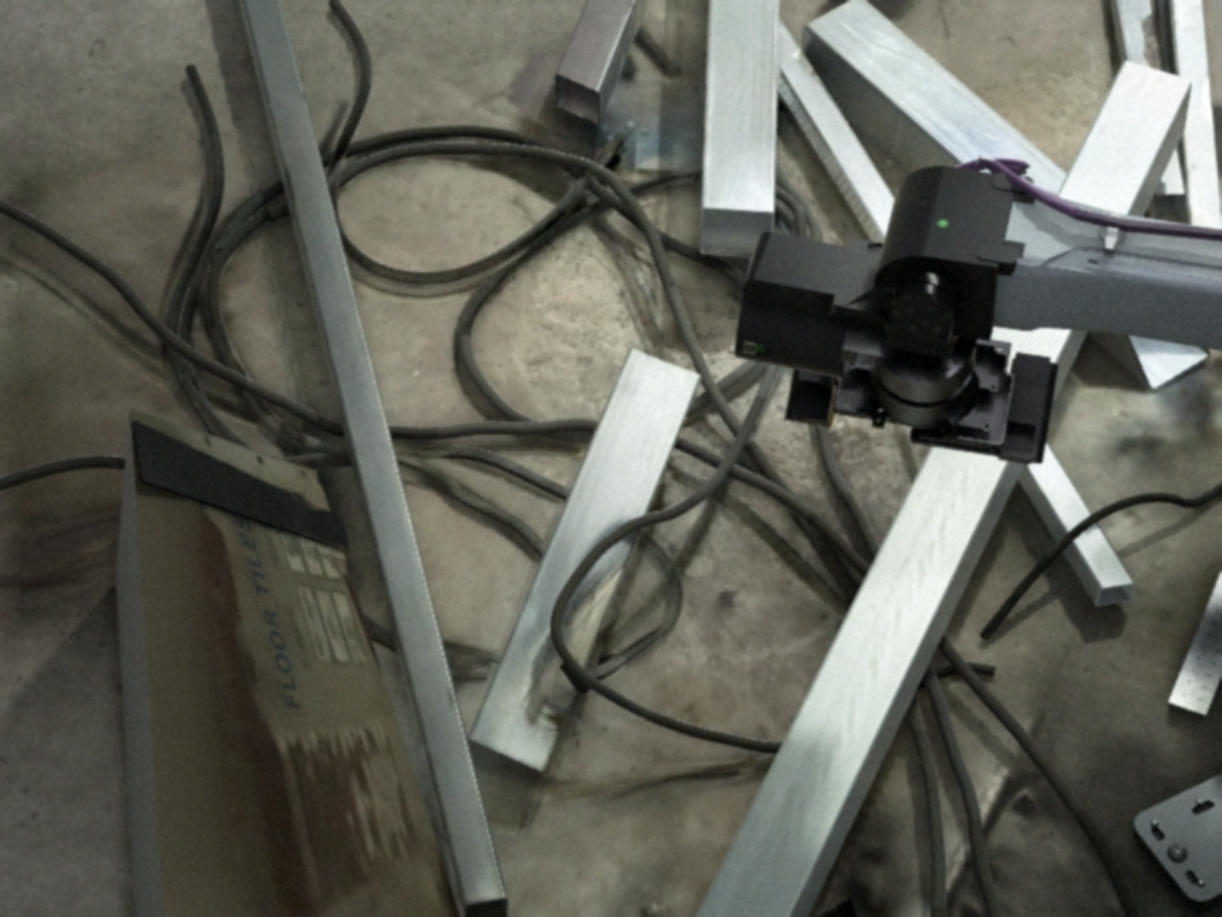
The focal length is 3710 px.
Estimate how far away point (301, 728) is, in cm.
215.0
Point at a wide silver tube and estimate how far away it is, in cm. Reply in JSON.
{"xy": [745, 177], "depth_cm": 246.9}
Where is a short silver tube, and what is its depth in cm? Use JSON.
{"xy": [640, 440], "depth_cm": 233.7}
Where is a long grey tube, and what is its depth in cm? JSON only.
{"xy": [409, 639], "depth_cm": 227.3}
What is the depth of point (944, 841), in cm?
221.4
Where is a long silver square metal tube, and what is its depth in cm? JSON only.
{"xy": [947, 545], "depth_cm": 226.3}
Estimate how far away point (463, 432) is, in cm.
240.9
